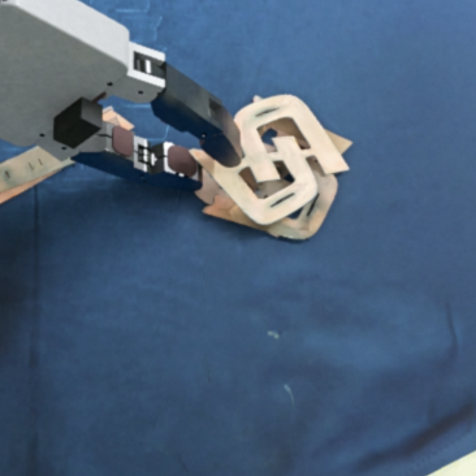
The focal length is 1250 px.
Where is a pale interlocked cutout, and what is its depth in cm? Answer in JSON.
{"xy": [330, 158], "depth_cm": 121.2}
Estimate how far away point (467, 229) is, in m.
1.189
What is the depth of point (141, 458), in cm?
106.6
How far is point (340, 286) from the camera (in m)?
1.154
